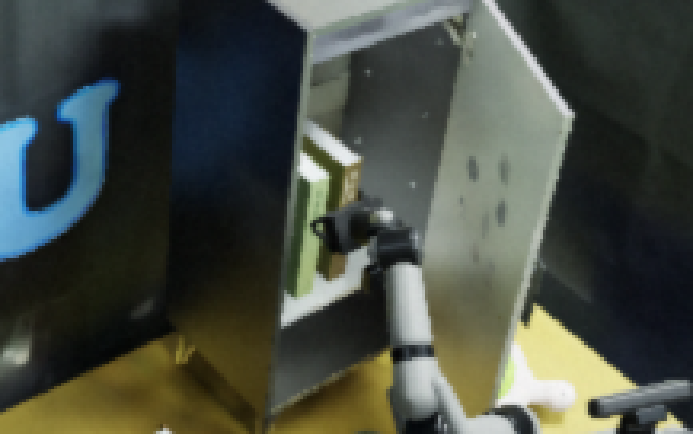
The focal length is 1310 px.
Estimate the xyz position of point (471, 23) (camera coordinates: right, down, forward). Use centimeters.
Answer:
(20.6, -32.1, 216.4)

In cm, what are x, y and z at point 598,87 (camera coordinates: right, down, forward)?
(59.1, -30.3, 303.6)

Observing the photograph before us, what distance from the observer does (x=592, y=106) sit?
3.078 meters

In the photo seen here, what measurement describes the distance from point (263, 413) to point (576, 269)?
47.21 inches

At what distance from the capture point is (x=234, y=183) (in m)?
2.219

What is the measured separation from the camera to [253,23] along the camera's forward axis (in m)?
2.007

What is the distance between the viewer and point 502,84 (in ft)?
6.783

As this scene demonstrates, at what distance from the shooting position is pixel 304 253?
230.2 centimetres

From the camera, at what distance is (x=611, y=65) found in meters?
2.978

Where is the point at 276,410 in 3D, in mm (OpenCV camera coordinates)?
(-125, 351, 2439)

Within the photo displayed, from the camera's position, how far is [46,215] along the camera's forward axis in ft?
7.795

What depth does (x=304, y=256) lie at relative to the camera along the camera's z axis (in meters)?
2.308

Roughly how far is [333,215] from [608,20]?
43.78 inches

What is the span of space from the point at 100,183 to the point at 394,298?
74.2cm

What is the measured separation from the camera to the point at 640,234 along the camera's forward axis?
3.142 metres
